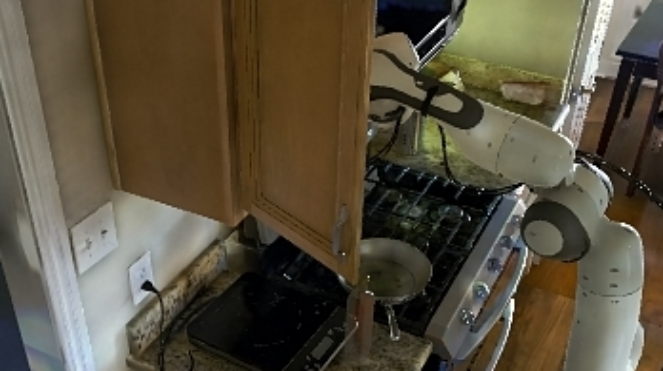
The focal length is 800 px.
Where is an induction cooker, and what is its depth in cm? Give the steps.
Pixel: (239, 335)
Opposite edges: (213, 301), (333, 357)
Apparent size = √((333 - 213)² + (357 - 301)²) = 132 px
True size ≈ 35.5 cm
Distance from the camera = focal length × true size / apparent size = 800 × 35.5 / 132 = 215.2 cm
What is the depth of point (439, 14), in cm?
215.5
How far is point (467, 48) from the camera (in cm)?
324.3
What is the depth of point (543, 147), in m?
1.344
